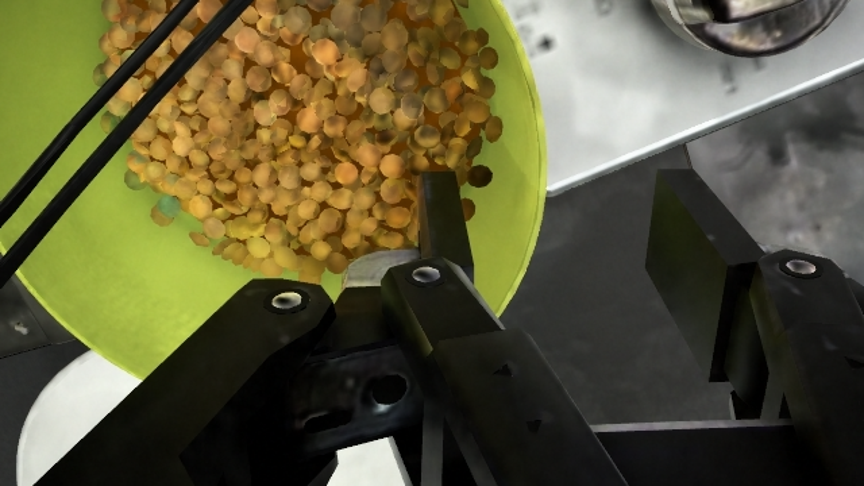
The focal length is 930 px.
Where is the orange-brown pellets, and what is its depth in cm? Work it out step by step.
Pixel: (451, 108)
Edge pixels: (356, 101), (495, 90)
Size in pixels = √((495 − 356)² + (101 − 90)²) = 139 px
True size ≈ 3.1 cm
Distance = focal length × true size / size in pixels = 930 × 3.1 / 139 = 20.7 cm
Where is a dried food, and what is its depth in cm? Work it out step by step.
Pixel: (286, 93)
Edge pixels: (221, 66), (346, 143)
Size in pixels = √((346 − 221)² + (143 − 66)²) = 147 px
True size ≈ 3.3 cm
Distance = focal length × true size / size in pixels = 930 × 3.3 / 147 = 20.9 cm
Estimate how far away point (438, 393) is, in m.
0.10
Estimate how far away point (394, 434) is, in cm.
12.8
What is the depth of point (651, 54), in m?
0.24
